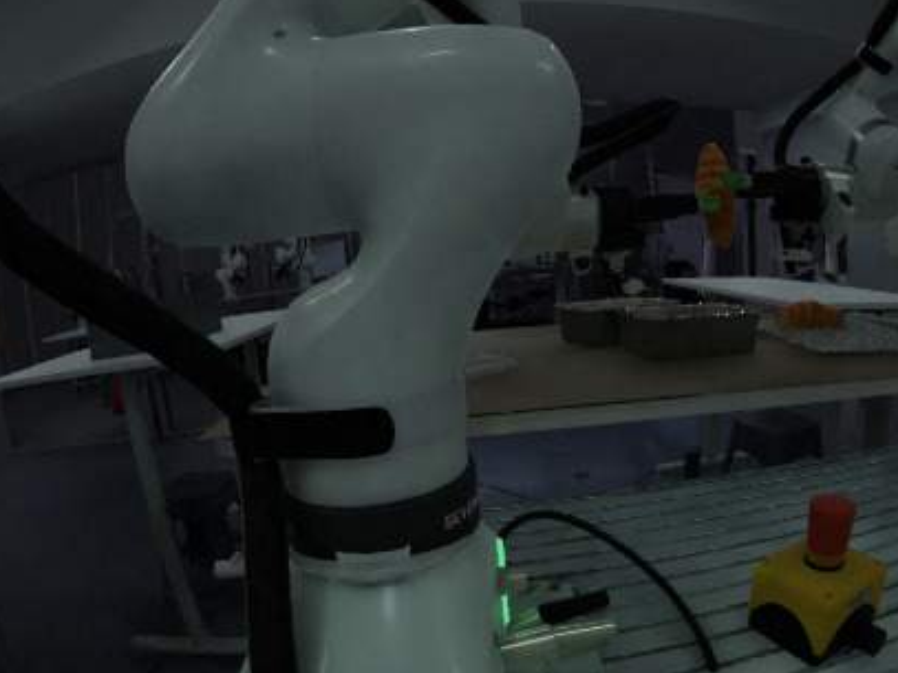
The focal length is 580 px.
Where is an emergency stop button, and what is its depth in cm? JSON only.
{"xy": [830, 592], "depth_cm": 32.6}
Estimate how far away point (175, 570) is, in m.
1.374
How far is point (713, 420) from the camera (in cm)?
260.8
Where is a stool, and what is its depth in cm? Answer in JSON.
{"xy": [768, 429], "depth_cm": 176.9}
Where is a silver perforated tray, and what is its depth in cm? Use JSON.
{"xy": [861, 338], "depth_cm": 83.6}
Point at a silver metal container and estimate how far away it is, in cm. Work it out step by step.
Position in the image: (724, 327)
Edges: (622, 335), (756, 328)
Apparent span = sqrt((756 - 622)^2 + (335 - 328)^2) = 134 px
True span ≈ 18.3 cm
Depth = focal length * true span / apparent span = 580 * 18.3 / 134 = 79.2 cm
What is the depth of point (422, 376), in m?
0.281
